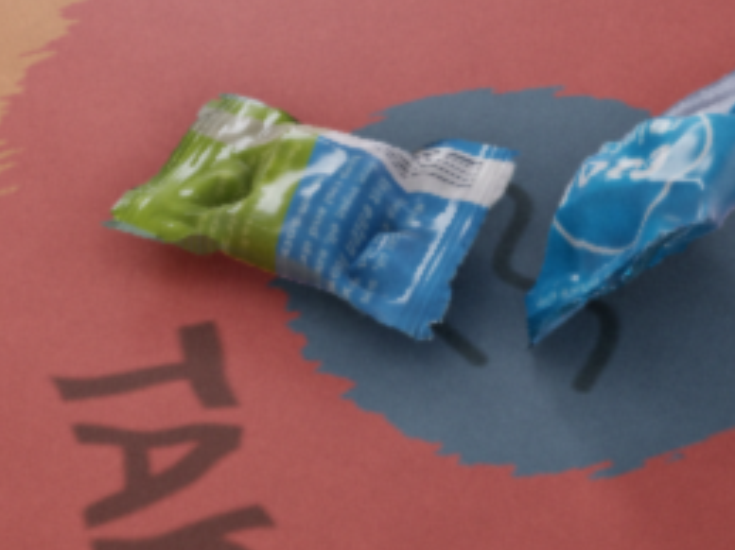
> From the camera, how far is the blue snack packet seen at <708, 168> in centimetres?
approximately 25.6 centimeters
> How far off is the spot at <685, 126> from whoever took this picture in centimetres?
approximately 26.5 centimeters
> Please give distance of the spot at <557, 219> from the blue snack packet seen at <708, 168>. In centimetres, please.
approximately 2.7 centimeters
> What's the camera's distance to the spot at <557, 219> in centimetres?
approximately 27.1 centimeters
